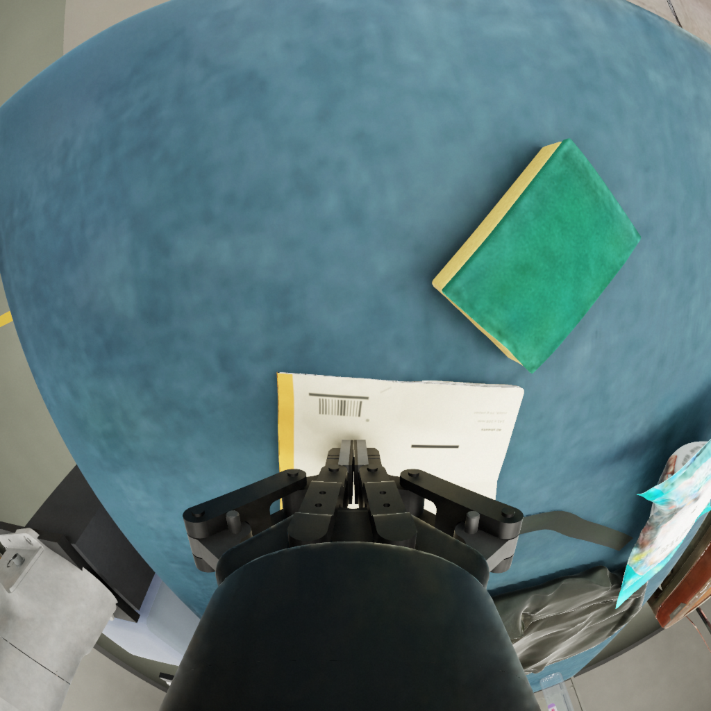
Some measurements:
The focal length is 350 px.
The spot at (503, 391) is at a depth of one hundred eighty-seven millimetres.
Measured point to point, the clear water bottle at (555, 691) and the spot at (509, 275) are nine hundred ninety-three millimetres apart.
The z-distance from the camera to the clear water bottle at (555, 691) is four hundred fifty-four millimetres.
